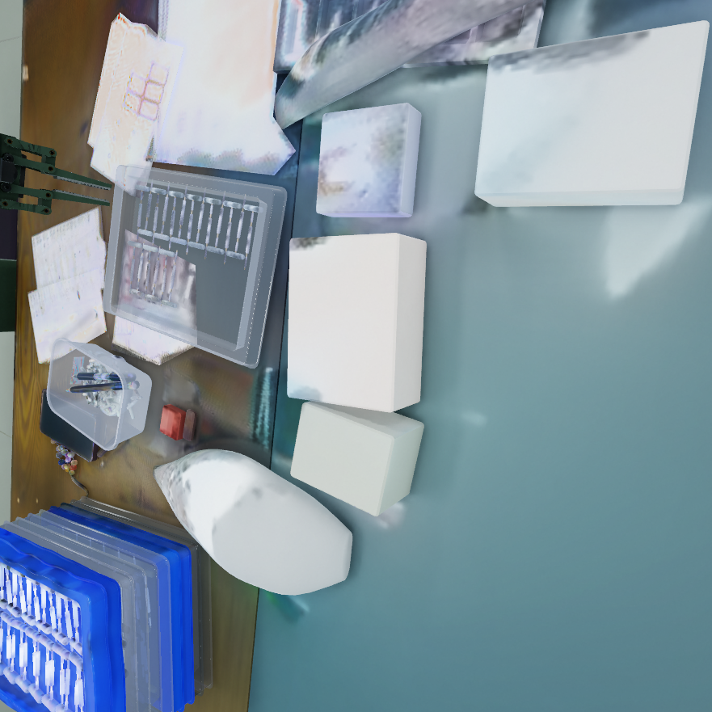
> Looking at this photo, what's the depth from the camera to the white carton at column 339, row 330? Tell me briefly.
It's about 52.1 centimeters away.
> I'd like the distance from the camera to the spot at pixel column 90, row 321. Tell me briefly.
Estimated at 83.9 centimeters.
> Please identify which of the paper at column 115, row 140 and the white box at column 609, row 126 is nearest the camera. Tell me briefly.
The white box, by the look of it.
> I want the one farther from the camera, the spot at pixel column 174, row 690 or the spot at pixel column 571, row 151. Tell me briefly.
The spot at pixel column 174, row 690 lies farther out.
